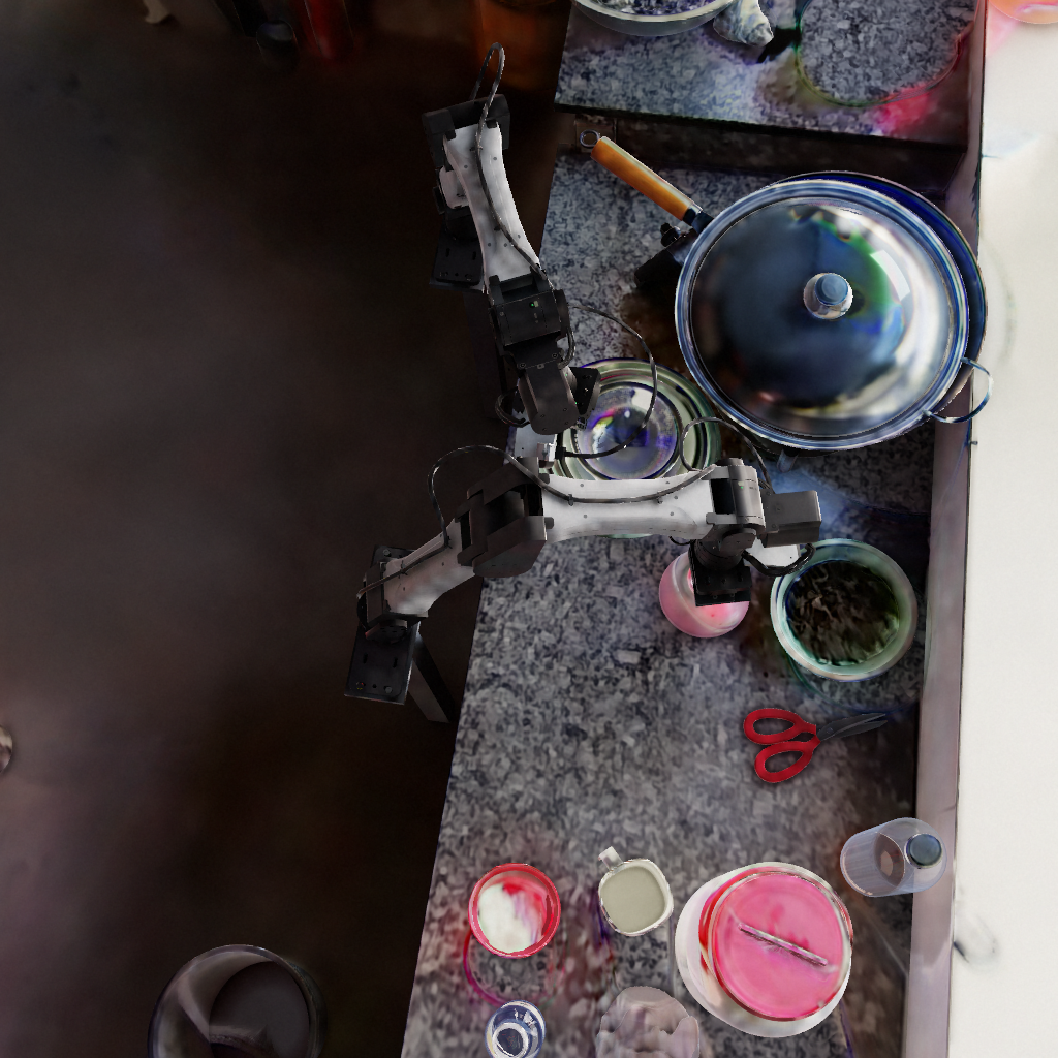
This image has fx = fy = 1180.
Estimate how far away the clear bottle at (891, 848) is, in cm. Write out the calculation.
Physical size: about 8.6 cm
Edges: (888, 821), (898, 894)
Apparent size = sqrt((898 - 888)^2 + (894 - 821)^2) = 74 px
Distance from the camera = focal length * physical size / apparent size = 1180 * 8.6 / 74 = 137.1 cm
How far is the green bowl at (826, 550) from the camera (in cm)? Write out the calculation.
Physical size: about 18.8 cm
Edges: (795, 660), (897, 564)
Apparent size = sqrt((897 - 795)^2 + (660 - 564)^2) = 140 px
Distance from the camera = focal length * physical size / apparent size = 1180 * 18.8 / 140 = 158.5 cm
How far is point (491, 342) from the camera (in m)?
2.081
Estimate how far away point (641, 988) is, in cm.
143.2
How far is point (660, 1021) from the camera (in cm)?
140.2
